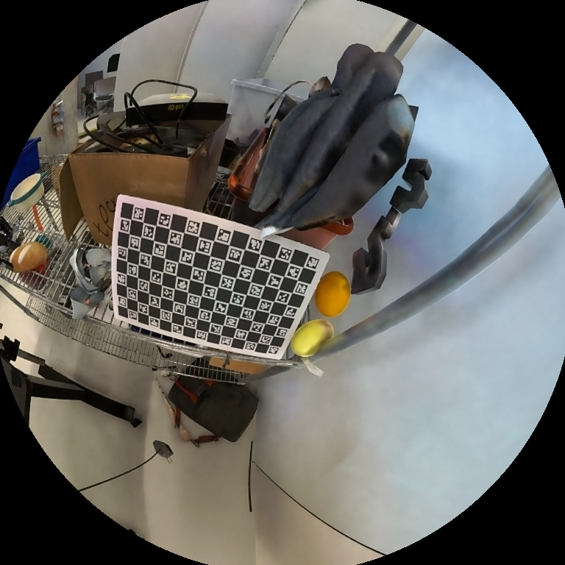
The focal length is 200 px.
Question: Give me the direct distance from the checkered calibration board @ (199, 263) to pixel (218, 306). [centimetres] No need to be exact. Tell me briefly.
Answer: About 7 centimetres, straight-line.

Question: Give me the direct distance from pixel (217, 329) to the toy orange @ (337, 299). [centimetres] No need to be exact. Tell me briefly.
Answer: About 19 centimetres, straight-line.

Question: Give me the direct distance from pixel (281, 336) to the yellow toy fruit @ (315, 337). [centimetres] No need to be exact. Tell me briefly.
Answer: About 5 centimetres, straight-line.

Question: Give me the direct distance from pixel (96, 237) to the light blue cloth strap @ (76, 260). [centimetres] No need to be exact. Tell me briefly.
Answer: About 6 centimetres, straight-line.

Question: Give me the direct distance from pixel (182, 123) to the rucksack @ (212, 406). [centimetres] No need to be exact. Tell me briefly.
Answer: About 90 centimetres, straight-line.

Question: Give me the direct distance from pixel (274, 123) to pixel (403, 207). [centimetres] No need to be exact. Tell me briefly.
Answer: About 19 centimetres, straight-line.

